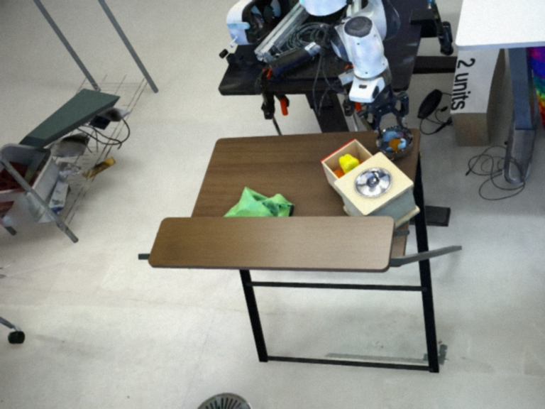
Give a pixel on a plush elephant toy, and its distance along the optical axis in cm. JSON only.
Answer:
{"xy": [394, 144], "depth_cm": 203.9}

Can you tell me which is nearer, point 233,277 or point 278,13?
point 278,13

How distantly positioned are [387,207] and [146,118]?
6.636ft

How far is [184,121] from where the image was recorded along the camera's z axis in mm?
3526

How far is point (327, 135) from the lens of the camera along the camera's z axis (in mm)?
2188

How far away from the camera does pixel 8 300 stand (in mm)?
3180

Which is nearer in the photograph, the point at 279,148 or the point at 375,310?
the point at 279,148

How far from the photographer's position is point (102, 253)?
3.17 m

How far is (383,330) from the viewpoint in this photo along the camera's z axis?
2535 millimetres

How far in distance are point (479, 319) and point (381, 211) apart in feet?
2.63

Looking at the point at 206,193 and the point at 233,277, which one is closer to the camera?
the point at 206,193

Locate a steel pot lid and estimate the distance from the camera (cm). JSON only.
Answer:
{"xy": [372, 177], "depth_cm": 187.3}

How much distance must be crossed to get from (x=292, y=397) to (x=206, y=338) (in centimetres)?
42.3

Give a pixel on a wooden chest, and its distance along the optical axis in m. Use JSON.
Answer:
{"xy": [405, 207], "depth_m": 1.896}

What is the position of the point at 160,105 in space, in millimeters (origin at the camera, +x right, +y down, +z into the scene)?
(-545, -483, 3653)

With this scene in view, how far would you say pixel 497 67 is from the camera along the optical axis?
2901 mm

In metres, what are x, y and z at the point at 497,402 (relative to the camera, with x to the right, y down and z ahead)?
(0.680, 0.598, 2.268)

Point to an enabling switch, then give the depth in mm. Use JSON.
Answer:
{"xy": [305, 51], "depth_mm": 2235}

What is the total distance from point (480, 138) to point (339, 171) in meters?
1.04

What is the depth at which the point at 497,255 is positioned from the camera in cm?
257.0

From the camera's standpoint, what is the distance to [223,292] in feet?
9.34
